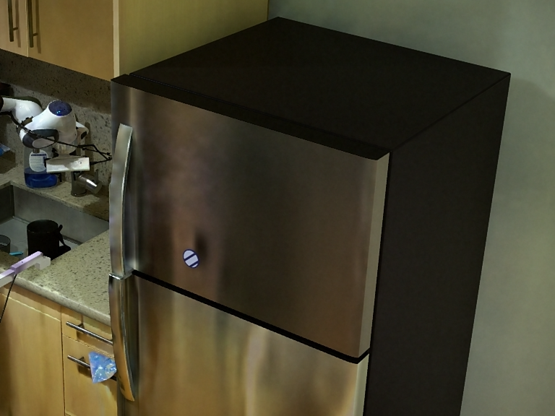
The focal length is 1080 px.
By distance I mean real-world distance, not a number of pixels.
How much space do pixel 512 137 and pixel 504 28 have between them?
0.993ft

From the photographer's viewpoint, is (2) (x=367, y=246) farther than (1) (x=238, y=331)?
No

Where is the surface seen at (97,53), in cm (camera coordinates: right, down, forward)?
(-53.8, -46.2, 323.5)

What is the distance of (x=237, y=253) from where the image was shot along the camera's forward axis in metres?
2.589

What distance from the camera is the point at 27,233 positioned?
11.756 feet

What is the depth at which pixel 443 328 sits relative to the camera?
296.3cm

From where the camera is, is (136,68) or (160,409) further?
(160,409)

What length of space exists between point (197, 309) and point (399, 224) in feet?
1.914

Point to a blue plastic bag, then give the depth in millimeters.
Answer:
[98, 362], 3265 millimeters

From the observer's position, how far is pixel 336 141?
92.98 inches

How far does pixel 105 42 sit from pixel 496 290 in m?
1.363

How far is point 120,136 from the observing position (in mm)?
2649

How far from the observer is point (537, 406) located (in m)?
3.226

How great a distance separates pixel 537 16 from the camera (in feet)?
9.207

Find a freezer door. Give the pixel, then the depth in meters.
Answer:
(241, 224), 2.548 meters

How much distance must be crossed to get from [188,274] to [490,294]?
38.45 inches

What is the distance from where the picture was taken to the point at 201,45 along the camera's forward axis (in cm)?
298.6

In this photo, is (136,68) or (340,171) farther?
(136,68)

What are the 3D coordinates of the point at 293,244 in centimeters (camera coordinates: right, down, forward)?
(3.7, 8.4, 248.2)
